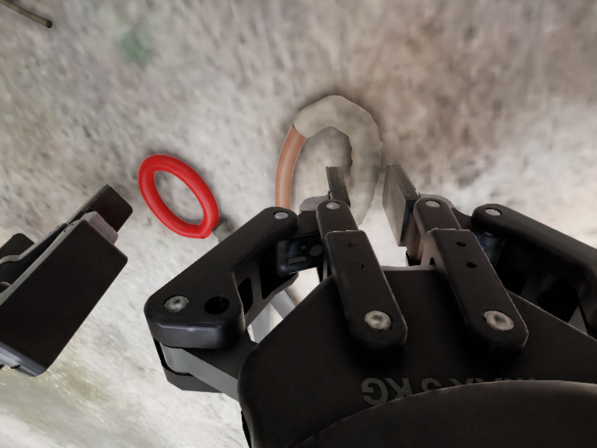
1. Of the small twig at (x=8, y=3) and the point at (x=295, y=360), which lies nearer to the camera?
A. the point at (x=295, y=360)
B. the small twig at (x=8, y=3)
A
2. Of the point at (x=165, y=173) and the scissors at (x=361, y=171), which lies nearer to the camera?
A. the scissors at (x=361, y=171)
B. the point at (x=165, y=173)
A
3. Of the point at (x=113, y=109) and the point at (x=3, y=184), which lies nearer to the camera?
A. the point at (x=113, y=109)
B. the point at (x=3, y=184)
A
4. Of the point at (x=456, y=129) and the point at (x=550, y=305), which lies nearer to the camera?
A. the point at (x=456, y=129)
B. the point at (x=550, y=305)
B
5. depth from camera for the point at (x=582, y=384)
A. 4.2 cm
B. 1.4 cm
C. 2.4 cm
A
